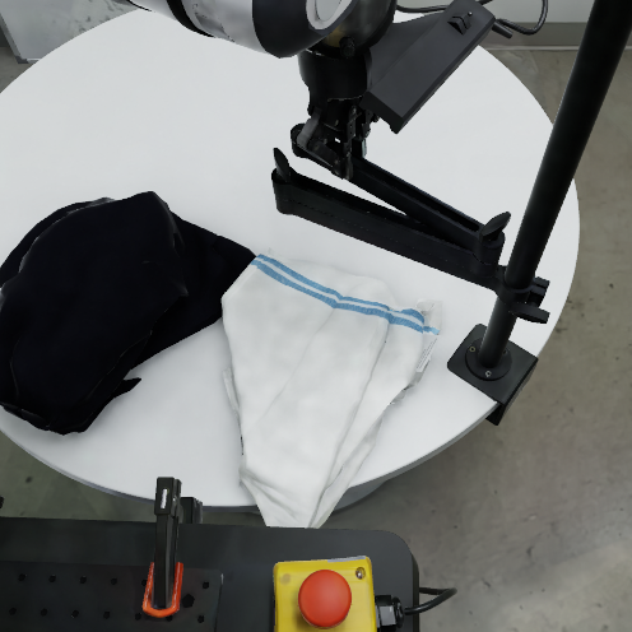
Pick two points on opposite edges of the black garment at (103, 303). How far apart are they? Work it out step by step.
Actual size ≈ 21.9 cm
Edges: (37, 223), (149, 358)
Size in the image = √((149 - 37)² + (358 - 223)²) = 175 px
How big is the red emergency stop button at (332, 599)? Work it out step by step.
Actual size ≈ 3.7 cm
Edges: (298, 599), (351, 599)
Size in the image = 351 - 298 = 53 px
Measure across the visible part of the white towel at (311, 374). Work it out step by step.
Actual size ≈ 31.2 cm
Edges: (263, 519), (346, 272)
Size in the image = √((346 - 263)² + (519 - 272)²) = 261 px
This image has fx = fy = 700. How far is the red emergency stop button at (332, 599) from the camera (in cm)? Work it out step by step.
Distance from the camera = focal length · actual size / size in the image = 700 · 3.7 / 53 = 48.9 cm
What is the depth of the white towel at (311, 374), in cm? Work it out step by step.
Distance from the camera = focal length · actual size / size in the image = 700 · 31.2 / 261 = 83.7 cm
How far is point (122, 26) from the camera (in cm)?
115.9
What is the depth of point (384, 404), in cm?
76.6
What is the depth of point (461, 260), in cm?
67.6
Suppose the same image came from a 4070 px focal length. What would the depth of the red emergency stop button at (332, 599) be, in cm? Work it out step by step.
Distance from the camera = focal length · actual size / size in the image = 4070 · 3.7 / 53 = 284.1 cm
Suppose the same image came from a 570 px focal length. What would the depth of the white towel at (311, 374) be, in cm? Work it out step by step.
Distance from the camera = focal length · actual size / size in the image = 570 · 31.2 / 261 = 68.1 cm
